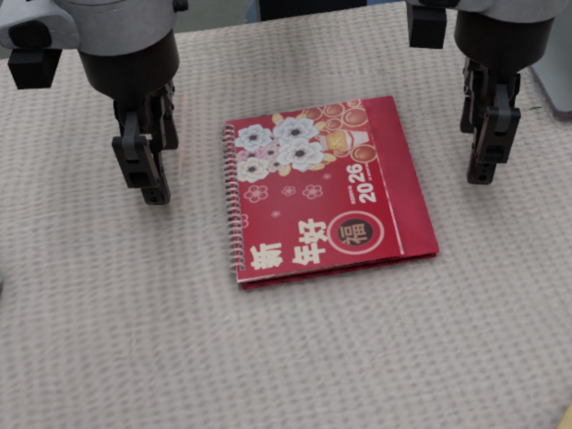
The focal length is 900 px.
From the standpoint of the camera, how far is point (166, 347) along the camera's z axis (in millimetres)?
737

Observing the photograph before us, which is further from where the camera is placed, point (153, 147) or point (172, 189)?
point (172, 189)

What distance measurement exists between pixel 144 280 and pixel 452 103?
1.179 ft

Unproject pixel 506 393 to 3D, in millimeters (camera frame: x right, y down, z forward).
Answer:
(169, 137, 686)

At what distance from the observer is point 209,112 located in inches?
36.38

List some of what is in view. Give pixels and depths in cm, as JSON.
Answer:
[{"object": "red booklet", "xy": [360, 172], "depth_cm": 82.9}]

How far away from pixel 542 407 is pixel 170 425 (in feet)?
0.921

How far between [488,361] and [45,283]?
0.377 metres

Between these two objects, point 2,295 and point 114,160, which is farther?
point 114,160

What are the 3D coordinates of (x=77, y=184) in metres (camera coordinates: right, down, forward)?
(-0.196, -0.029, 0.866)

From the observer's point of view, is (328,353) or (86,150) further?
(86,150)

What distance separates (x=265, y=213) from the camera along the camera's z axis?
80.5 cm

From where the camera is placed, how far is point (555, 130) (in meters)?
0.875

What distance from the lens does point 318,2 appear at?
1.158 meters

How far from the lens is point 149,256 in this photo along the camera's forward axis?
80.1cm

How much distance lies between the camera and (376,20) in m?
1.012

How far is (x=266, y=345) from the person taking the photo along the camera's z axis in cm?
73.0

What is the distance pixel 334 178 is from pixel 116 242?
20.3cm
